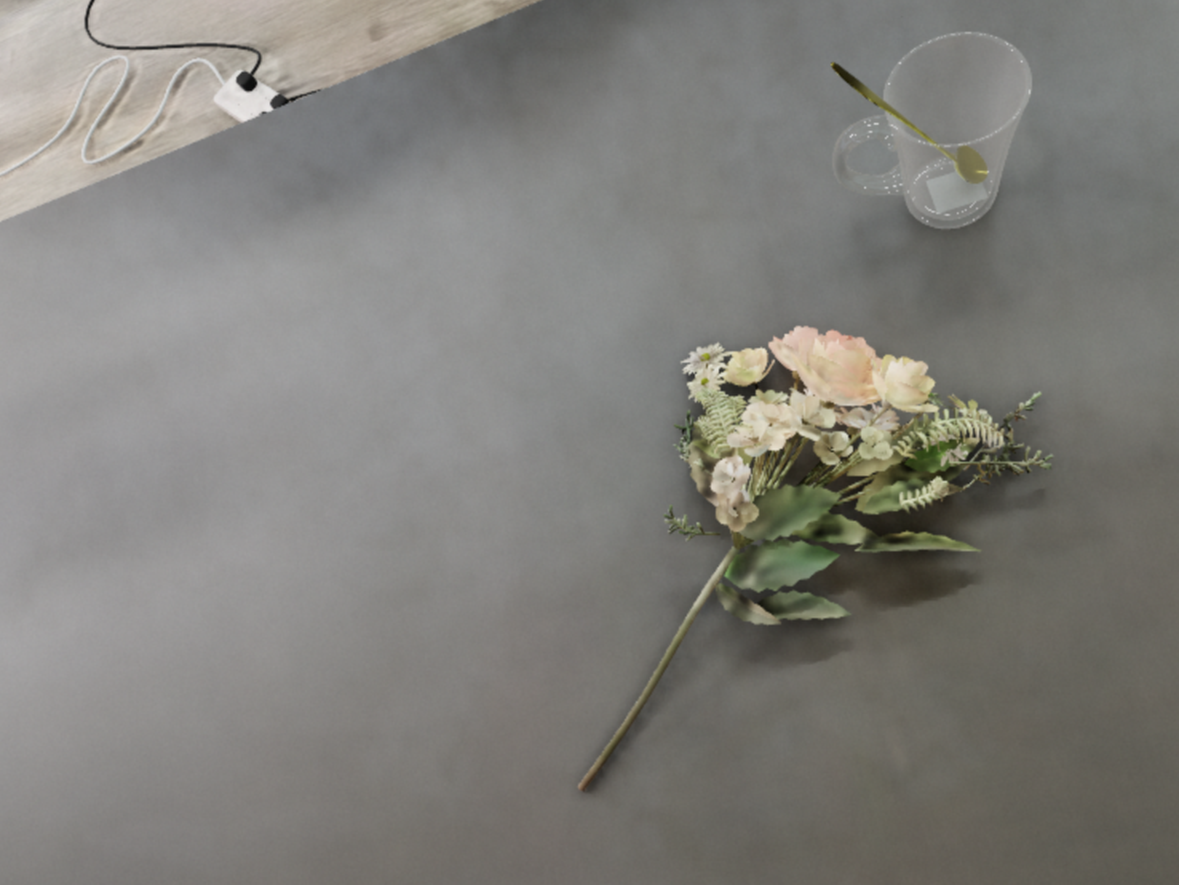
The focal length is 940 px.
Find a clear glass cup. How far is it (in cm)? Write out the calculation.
Position in the image: (930, 83)
Edges: (883, 95), (1007, 152)
Span in the image = √((1007 − 883)² + (152 − 95)²) = 136 px
Actual span ≈ 8.1 cm
Depth = focal length × actual span ÷ span in the image = 940 × 8.1 ÷ 136 = 56.0 cm
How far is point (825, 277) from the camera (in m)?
0.642
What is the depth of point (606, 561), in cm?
62.3
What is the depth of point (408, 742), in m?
0.623
